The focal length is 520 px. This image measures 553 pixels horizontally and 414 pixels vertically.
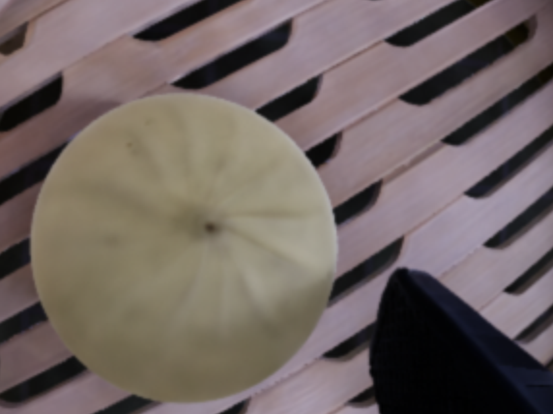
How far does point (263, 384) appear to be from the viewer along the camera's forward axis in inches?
4.36

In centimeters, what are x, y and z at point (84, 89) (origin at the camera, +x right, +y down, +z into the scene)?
(-4.0, -2.5, 10.1)

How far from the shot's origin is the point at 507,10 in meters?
0.126

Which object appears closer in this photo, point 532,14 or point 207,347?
point 207,347

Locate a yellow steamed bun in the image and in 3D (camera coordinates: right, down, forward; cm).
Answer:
[203, 300], at (-1.0, 1.3, 7.0)

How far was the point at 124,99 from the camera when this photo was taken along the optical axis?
10.3cm

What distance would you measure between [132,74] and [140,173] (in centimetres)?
4.1

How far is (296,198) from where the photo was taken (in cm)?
8.0

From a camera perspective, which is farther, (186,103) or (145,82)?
(145,82)

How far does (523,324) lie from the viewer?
127 mm

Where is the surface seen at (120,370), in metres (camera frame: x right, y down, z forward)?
(-0.023, 0.025, 0.072)

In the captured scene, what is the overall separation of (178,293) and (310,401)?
0.059 metres

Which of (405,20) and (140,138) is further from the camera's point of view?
(405,20)

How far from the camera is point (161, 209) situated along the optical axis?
0.070 m

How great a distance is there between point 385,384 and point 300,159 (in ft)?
0.135

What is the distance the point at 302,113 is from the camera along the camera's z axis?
0.112 m

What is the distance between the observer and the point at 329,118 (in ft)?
0.372
